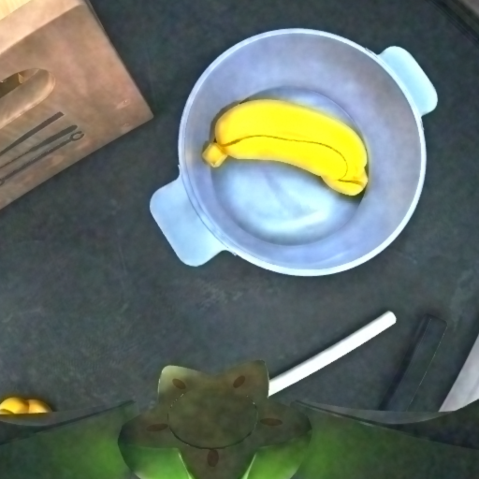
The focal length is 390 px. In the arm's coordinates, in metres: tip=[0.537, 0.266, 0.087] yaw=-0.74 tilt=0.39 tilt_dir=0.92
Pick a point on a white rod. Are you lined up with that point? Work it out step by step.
White rod: pixel (302, 369)
Going straight down, the gripper lands at: (217, 326)
Gap right in the image ≈ 0.051 m
Gap up in the image ≈ -0.026 m
Image right, in the arm's axes = (cos(yaw), sin(yaw)) = (cos(-0.74), sin(-0.74)) = (0.738, -0.674)
Image up, in the arm's axes = (-sin(yaw), cos(yaw)) = (0.674, 0.738)
Move = gap right · image right + gap up · image up = 0.051 · (0.738, -0.674) + (-0.026) · (0.674, 0.738) = (0.020, -0.054) m
Target = tip + move = (0.537, 0.266) + (0.020, -0.054) = (0.557, 0.212) m
Distance to move = √(0.020² + (-0.054)²) = 0.058 m
Lined up (within 0.02 m)? 0.058 ≥ 0.02, so no
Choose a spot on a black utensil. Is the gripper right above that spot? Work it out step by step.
Black utensil: pixel (416, 369)
Going straight down, the gripper lands at: (217, 326)
Gap right in the image ≈ 0.125 m
Gap up in the image ≈ -0.031 m
Image right, in the arm's axes = (cos(yaw), sin(yaw)) = (cos(-0.74), sin(-0.74)) = (0.738, -0.674)
Image up, in the arm's axes = (-sin(yaw), cos(yaw)) = (0.674, 0.738)
Move = gap right · image right + gap up · image up = 0.125 · (0.738, -0.674) + (-0.031) · (0.674, 0.738) = (0.071, -0.107) m
Target = tip + move = (0.537, 0.266) + (0.071, -0.107) = (0.608, 0.159) m
Distance to move = √(0.071² + (-0.107)²) = 0.128 m
Lined up (within 0.02 m)? 0.128 ≥ 0.02, so no
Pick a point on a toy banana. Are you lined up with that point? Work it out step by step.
Toy banana: pixel (286, 125)
Going straight down, the gripper lands at: (217, 326)
Gap right in the image ≈ 0.036 m
Gap up in the image ≈ 0.109 m
Image right, in the arm's axes = (cos(yaw), sin(yaw)) = (cos(-0.74), sin(-0.74)) = (0.738, -0.674)
Image up, in the arm's axes = (-sin(yaw), cos(yaw)) = (0.674, 0.738)
Move = gap right · image right + gap up · image up = 0.036 · (0.738, -0.674) + 0.109 · (0.674, 0.738) = (0.100, 0.056) m
Target = tip + move = (0.537, 0.266) + (0.100, 0.056) = (0.637, 0.322) m
Distance to move = √(0.100² + 0.056²) = 0.115 m
Lined up (within 0.02 m)? 0.115 ≥ 0.02, so no
